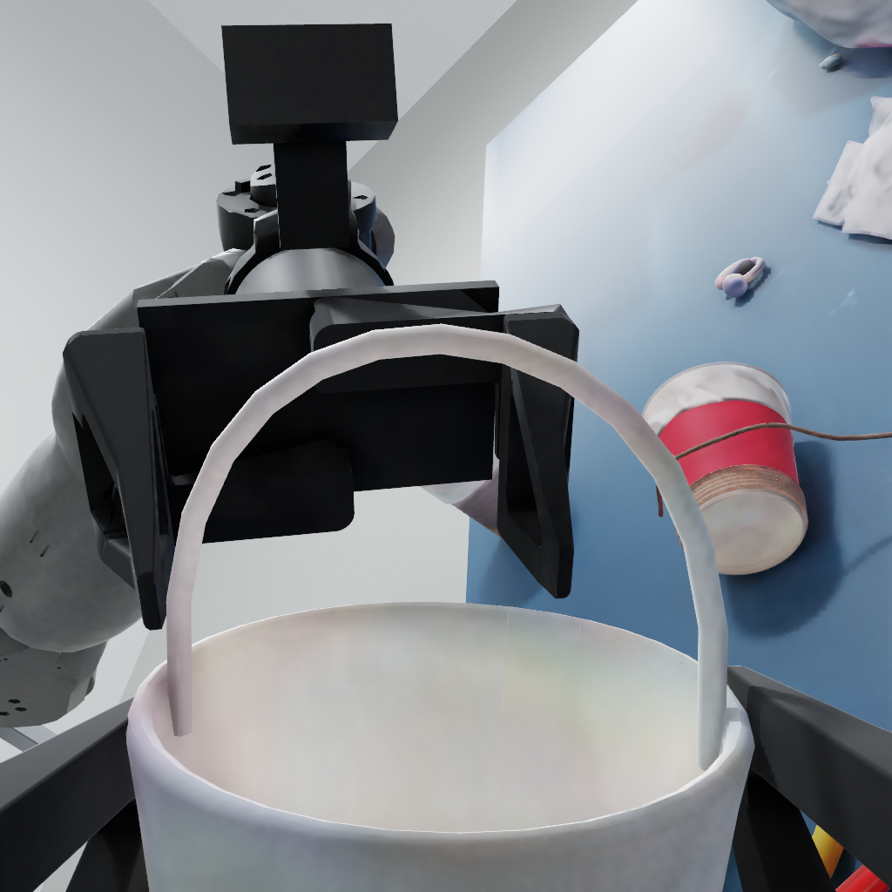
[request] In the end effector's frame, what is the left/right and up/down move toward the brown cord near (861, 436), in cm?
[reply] Shift 17.2 cm right and 6.8 cm down.
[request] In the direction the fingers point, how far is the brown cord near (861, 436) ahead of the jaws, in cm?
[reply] I'd say 29.0 cm.
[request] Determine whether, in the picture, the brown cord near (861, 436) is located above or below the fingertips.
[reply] The brown cord near (861, 436) appears above the fingertips in the picture.
